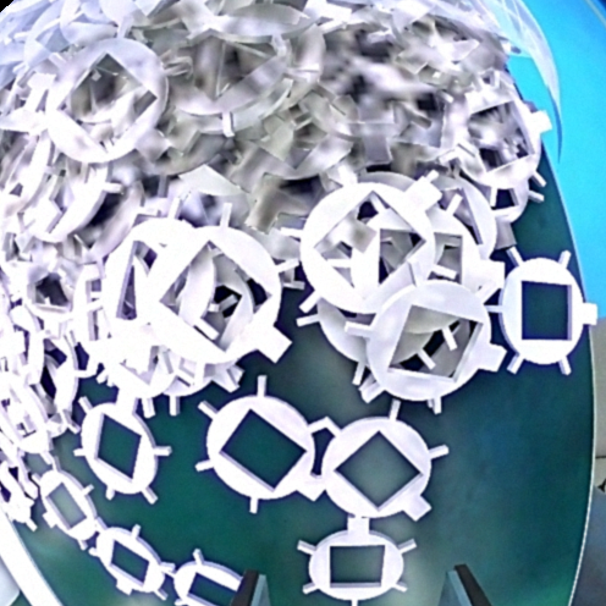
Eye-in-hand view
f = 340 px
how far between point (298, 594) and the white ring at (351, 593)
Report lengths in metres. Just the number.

0.023

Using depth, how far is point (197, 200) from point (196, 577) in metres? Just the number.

0.150

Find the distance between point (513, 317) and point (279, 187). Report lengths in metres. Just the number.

0.086

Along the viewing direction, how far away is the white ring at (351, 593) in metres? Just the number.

0.097

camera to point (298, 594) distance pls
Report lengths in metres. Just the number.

0.103

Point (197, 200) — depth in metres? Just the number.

0.098

